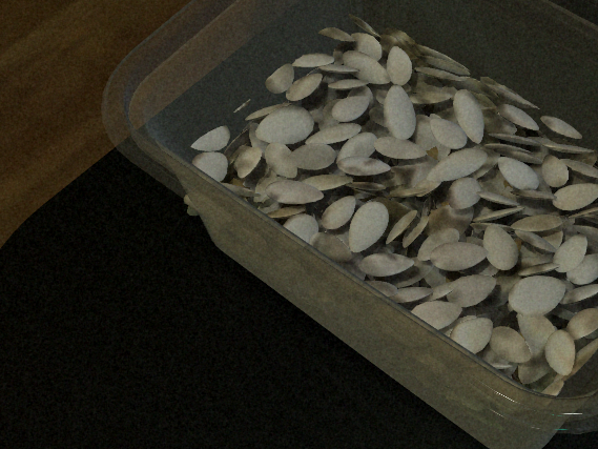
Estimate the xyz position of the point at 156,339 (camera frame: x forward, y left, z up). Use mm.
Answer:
(410, 47, -38)

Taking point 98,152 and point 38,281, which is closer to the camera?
point 38,281

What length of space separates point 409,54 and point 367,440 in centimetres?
14.1

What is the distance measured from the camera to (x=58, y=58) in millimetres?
1448

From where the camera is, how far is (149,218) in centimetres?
43.9

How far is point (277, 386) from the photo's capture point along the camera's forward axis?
15.70 inches

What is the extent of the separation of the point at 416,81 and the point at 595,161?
0.069 metres

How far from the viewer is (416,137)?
42.3cm

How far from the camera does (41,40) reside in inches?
57.69

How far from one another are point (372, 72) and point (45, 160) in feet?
3.193

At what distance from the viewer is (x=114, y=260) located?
1.408 feet

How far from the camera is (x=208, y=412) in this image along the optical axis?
1.293 ft

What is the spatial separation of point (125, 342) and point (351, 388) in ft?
0.250

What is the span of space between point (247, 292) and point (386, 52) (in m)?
0.101

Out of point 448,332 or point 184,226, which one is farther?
point 184,226

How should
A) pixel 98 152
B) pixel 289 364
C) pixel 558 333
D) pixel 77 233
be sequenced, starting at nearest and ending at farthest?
pixel 558 333, pixel 289 364, pixel 77 233, pixel 98 152

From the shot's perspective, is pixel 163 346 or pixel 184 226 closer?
pixel 163 346

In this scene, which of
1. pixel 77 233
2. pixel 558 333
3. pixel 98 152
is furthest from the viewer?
pixel 98 152

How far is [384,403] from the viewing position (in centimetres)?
39.4

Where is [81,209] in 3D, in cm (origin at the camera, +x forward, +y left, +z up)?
(44.2, 7.8, 0.5)

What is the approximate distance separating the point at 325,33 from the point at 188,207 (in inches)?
3.15

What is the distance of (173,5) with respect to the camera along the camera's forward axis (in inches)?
58.75

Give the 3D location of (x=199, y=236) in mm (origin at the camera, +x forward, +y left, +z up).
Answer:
(434, 35, -4)
